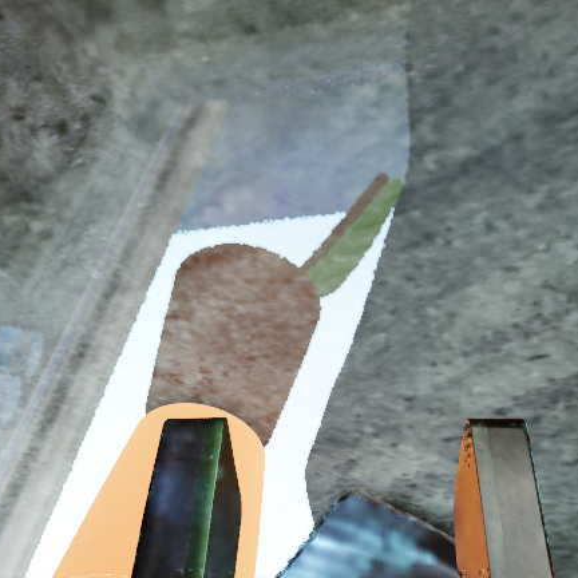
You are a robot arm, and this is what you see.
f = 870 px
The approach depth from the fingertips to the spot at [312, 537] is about 149 millimetres.
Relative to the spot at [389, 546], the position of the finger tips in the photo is higher.
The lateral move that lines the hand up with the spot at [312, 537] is 18 millimetres to the left.
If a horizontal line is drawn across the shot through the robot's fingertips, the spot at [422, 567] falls below it.
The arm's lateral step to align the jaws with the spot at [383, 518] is 15 millimetres to the right.
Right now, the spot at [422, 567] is 337 millimetres from the gripper tips.
